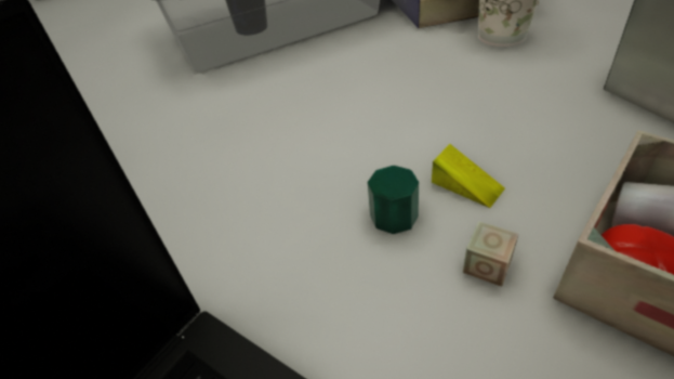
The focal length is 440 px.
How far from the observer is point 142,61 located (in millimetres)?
646

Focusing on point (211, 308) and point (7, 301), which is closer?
point (7, 301)

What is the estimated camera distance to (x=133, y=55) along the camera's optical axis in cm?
66.3

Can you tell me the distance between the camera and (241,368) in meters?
0.275

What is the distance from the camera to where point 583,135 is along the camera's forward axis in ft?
1.399

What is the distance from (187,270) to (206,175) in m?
0.116

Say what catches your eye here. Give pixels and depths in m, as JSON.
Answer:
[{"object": "picture cube", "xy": [491, 251], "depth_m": 0.304}, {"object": "green block", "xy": [398, 217], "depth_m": 0.348}, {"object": "yellow wedge", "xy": [478, 188], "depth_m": 0.377}]

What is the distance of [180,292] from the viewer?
288 mm

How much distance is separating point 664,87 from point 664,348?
0.881ft

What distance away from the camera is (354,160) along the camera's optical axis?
434 millimetres

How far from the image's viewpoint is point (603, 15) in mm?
602

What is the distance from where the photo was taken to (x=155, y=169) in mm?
457

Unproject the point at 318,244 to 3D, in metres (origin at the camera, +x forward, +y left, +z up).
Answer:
(0.362, 0.015, -0.045)

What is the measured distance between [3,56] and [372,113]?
14.60 inches

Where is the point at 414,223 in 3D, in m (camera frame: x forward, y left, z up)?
(0.368, -0.065, -0.029)

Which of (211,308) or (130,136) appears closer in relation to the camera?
(211,308)

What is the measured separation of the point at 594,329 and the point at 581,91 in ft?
0.962

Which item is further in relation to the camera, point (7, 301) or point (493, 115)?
point (493, 115)
